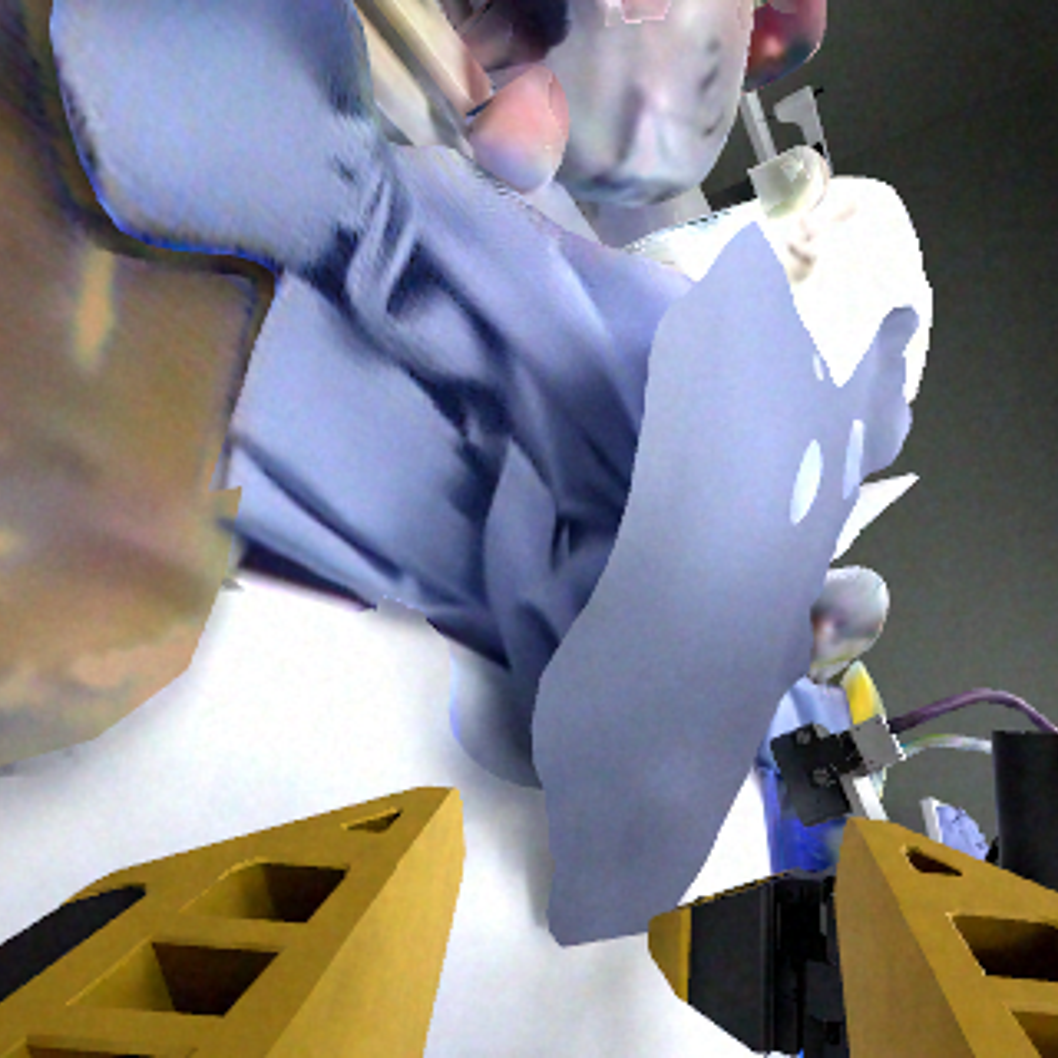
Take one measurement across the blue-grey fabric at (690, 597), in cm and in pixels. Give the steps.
True size ≈ 32.8 cm
Edges: (551, 932), (805, 324)
Apparent size = √((805 - 551)² + (932 - 324)²) = 659 px
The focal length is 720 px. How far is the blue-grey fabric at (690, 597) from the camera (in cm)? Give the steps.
Depth = focal length · true size / apparent size = 720 · 32.8 / 659 = 35.8 cm
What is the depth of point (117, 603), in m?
0.178
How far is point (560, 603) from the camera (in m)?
0.354
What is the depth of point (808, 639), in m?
0.506
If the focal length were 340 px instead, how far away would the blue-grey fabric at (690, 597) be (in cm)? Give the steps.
Depth = focal length · true size / apparent size = 340 · 32.8 / 659 = 16.9 cm
